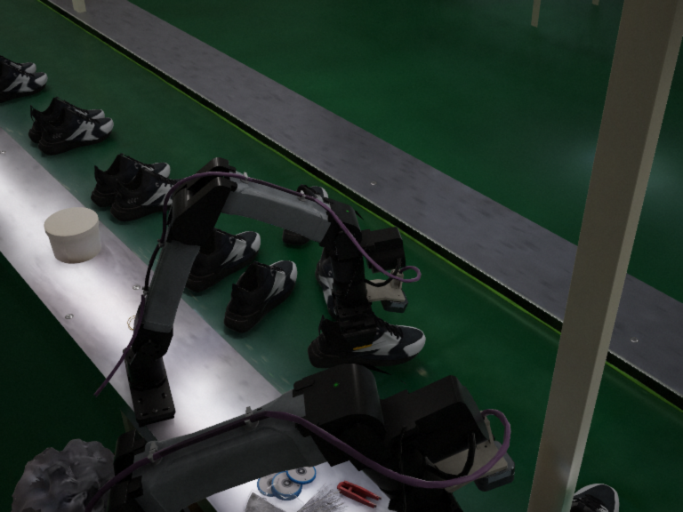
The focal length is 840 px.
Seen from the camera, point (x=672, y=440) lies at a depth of 148 cm.
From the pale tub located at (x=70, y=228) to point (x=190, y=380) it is 51 cm.
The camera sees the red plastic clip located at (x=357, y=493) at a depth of 136 cm.
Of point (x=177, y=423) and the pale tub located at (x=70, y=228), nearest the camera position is point (x=177, y=423).
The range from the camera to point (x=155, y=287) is 140 cm.
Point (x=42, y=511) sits 166 cm from the camera.
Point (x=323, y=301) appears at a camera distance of 180 cm.
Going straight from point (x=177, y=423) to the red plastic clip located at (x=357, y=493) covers 35 cm.
